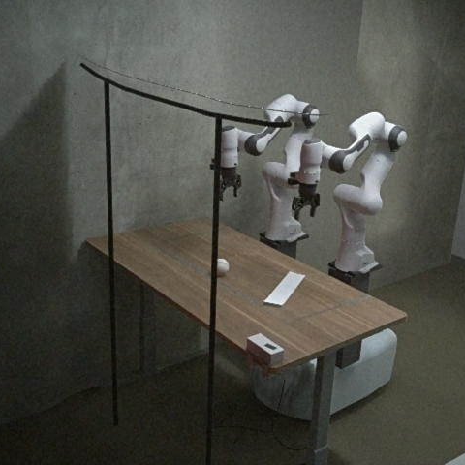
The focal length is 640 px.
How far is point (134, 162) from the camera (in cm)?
324.2
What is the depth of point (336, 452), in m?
3.119
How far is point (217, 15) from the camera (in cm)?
331.2
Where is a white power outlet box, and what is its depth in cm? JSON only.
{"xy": [276, 355], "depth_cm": 219.0}
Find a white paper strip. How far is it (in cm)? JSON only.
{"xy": [286, 289], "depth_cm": 278.4}
